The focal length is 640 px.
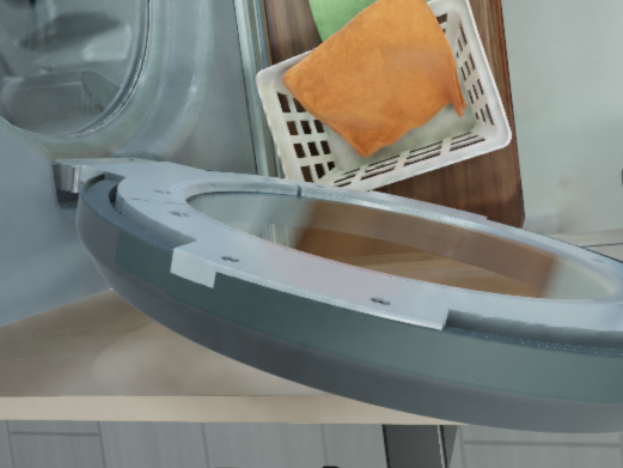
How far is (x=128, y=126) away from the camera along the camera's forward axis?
1.193 feet

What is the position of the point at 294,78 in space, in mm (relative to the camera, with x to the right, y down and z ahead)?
(-11, -102, 415)

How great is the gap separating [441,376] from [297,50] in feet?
1.269

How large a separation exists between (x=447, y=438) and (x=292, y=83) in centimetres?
26.7

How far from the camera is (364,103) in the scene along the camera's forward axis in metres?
0.439

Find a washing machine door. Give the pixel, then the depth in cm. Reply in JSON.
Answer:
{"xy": [276, 250], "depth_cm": 18.1}

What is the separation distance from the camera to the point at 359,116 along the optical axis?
450mm

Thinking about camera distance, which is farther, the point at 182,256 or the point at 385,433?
the point at 385,433

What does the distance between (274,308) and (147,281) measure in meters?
0.040

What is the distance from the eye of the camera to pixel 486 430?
1357 mm

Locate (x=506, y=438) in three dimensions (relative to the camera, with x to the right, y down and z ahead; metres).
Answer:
(0.401, 0.421, 1.347)

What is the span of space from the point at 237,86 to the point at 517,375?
0.347 metres

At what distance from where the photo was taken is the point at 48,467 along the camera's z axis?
5.644ft

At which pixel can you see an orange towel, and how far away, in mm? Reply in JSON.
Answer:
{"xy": [411, 52], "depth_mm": 404}

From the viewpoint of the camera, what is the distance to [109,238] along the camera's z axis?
18.1 centimetres

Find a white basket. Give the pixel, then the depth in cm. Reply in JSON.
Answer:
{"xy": [454, 123], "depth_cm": 45.9}

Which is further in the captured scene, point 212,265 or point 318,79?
point 318,79

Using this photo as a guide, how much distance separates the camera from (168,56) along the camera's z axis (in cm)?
41.2

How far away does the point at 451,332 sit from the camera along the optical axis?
0.471 feet

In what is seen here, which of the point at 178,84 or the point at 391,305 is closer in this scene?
the point at 391,305
